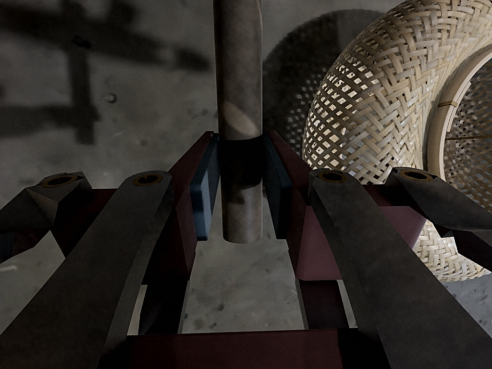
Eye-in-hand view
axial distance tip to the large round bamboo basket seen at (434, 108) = 5.4 inches.
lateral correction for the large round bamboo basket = Right.
